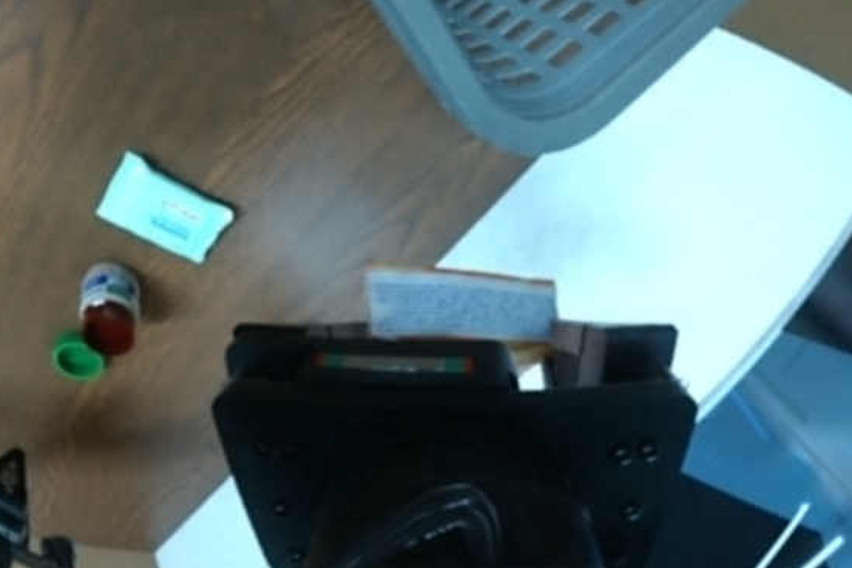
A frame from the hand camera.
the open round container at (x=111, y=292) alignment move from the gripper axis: 34.4 centimetres left, then 6.0 centimetres down
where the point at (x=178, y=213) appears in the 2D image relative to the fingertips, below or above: above
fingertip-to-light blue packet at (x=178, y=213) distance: 34.7 centimetres
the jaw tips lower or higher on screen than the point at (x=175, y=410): higher
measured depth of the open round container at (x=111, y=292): 36.7 centimetres
